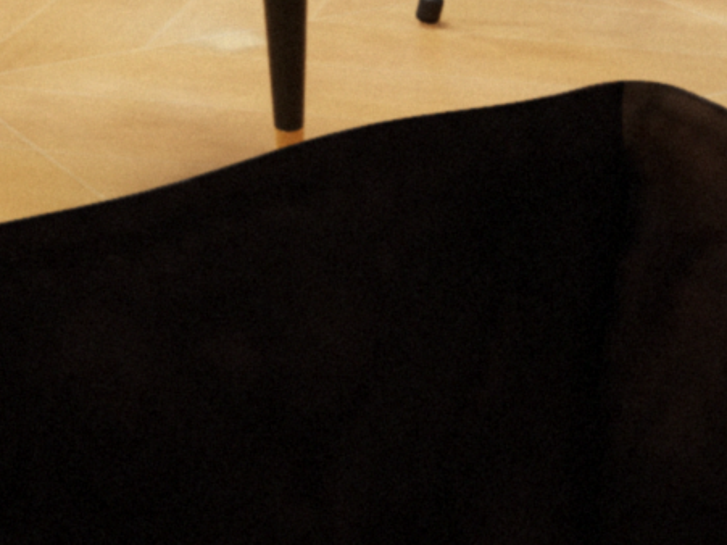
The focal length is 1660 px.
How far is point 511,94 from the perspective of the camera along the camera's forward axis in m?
1.598

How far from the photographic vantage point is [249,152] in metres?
1.451

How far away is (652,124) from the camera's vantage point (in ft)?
1.828

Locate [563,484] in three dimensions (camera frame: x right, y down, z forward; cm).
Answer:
(7.0, 7.4, 57.9)

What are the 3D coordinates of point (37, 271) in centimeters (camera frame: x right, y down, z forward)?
(-9.4, 0.0, 49.7)

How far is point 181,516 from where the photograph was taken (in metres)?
0.522

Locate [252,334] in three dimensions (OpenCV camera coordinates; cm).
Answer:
(-3.4, 1.9, 52.1)

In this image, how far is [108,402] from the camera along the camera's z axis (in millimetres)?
509

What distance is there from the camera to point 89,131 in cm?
148.7

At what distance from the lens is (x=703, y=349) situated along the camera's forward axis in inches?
21.09

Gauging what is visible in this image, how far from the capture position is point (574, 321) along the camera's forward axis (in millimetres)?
569

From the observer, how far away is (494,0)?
1873 mm
